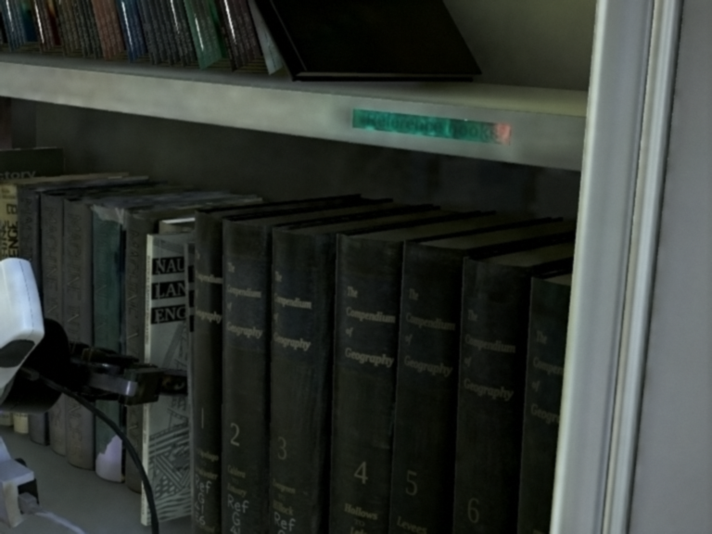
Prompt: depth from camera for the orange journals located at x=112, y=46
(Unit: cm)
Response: 95.2

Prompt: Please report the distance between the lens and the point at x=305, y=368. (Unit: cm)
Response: 75.2

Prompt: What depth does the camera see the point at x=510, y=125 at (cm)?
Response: 54.1

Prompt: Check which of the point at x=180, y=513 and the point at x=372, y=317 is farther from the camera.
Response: point at x=180, y=513

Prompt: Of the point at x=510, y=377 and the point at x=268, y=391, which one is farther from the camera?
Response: point at x=268, y=391

